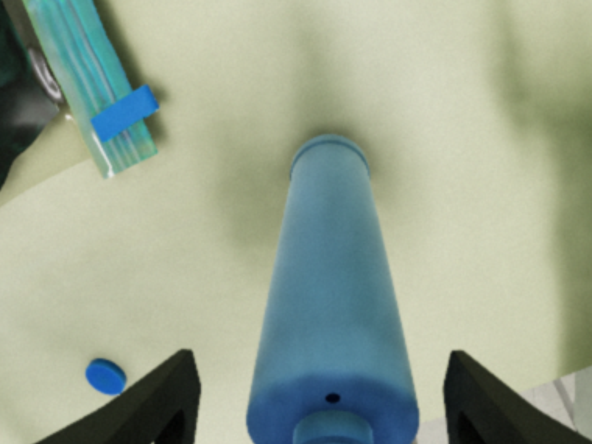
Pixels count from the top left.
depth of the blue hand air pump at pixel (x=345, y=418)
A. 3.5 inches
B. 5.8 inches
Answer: A.
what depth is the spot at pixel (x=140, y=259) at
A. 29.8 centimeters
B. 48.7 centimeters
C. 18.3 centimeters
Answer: A.
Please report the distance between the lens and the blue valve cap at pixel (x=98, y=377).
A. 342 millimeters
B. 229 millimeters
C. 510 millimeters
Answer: A.
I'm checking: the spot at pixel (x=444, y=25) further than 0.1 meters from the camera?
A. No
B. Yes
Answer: B.
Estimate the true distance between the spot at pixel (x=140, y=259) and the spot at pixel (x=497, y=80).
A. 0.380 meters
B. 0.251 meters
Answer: B.
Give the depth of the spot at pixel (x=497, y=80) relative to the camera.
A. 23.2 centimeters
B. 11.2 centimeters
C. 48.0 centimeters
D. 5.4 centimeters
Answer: A.
